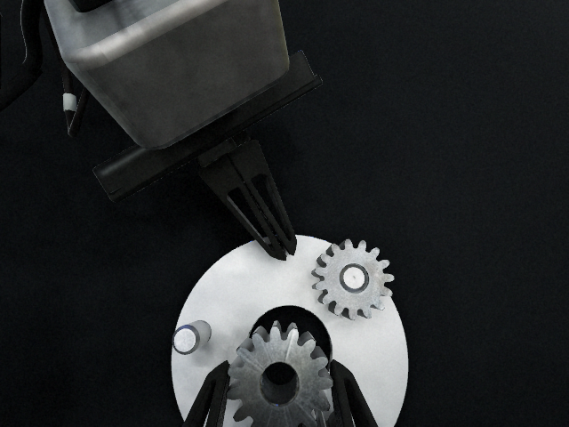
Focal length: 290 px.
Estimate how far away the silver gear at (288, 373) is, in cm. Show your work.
Physical size: about 4.1 cm
Edge pixels: (227, 373), (328, 373)
Size in the image = 328 - 227 = 101 px
Distance = focal length * physical size / size in the image = 290 * 4.1 / 101 = 11.8 cm
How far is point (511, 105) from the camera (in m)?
0.214
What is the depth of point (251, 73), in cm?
6.3
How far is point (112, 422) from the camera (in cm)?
16.7
